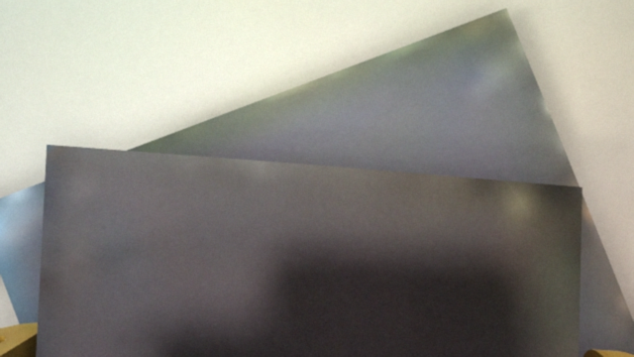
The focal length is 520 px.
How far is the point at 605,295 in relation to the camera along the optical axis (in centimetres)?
10.6

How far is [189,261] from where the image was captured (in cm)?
8.6

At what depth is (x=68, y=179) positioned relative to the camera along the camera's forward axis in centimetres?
8.7

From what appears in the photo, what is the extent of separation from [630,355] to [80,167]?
3.84 inches

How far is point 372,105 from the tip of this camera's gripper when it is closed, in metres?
0.05

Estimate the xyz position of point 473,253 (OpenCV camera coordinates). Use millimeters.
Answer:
(26, 13, 86)

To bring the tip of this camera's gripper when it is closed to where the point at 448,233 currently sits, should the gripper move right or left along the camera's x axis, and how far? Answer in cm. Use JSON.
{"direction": "right", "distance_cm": 2.2}

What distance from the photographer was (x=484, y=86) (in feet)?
0.35

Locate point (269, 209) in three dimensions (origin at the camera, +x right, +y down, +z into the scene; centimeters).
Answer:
(-0.8, 0.5, 8.7)

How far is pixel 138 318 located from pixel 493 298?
59mm

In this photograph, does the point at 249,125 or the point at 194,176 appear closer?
the point at 194,176

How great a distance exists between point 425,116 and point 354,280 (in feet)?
0.13

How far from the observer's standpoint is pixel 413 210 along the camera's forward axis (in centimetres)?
8.7

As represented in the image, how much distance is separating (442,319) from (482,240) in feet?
0.05

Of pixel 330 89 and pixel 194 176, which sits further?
pixel 330 89

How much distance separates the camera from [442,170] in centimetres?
10.7

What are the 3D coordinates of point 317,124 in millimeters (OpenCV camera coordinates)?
(0, -11, 107)

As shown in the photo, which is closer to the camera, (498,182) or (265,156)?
(498,182)

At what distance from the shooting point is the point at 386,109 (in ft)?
0.35

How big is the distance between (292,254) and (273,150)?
0.092 feet

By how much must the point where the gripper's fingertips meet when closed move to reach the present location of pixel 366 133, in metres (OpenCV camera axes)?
(0.010, -0.042, 0.012)

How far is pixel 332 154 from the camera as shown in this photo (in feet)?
0.35

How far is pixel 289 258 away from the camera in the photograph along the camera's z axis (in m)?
0.09

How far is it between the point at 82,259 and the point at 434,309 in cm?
5.9
